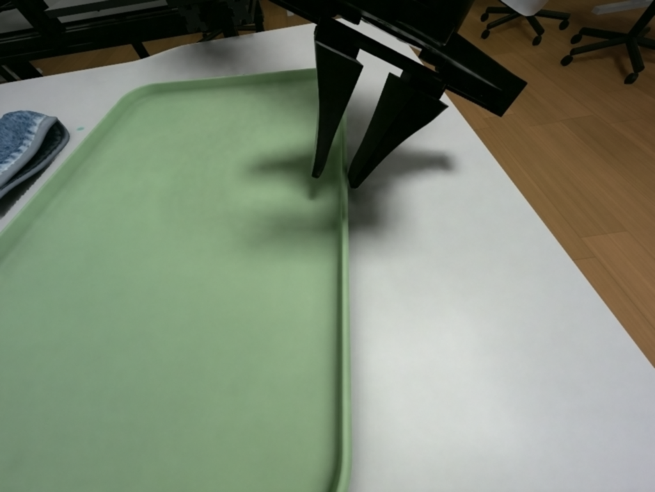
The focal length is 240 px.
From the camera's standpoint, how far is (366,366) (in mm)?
124

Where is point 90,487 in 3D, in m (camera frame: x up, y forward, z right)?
(-0.109, 0.107, -0.107)

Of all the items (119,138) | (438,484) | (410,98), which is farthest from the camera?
(119,138)

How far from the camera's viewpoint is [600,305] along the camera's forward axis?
129 millimetres

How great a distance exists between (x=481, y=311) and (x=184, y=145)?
0.948 feet

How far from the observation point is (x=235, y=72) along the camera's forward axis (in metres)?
0.320

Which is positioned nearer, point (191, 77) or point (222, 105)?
point (222, 105)

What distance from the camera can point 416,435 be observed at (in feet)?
0.355

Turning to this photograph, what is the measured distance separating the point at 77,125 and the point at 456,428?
46.0 centimetres

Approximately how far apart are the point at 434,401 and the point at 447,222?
109mm

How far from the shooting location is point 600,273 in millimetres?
874

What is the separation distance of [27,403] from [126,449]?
6.9 cm

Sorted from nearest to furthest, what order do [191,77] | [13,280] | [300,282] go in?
[300,282]
[13,280]
[191,77]

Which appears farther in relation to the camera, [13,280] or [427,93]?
[13,280]

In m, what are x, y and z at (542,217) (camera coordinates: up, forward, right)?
(0.123, 1.018, 0.924)

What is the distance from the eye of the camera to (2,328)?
0.499 ft

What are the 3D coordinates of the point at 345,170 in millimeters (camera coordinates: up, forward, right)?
(57, 180, 13)

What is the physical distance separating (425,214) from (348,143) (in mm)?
102

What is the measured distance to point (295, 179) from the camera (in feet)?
0.651

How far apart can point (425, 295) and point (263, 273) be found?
0.102 meters

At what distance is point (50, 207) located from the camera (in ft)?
0.676

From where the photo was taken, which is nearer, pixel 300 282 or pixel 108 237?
pixel 300 282

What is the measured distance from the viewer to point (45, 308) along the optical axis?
157 millimetres
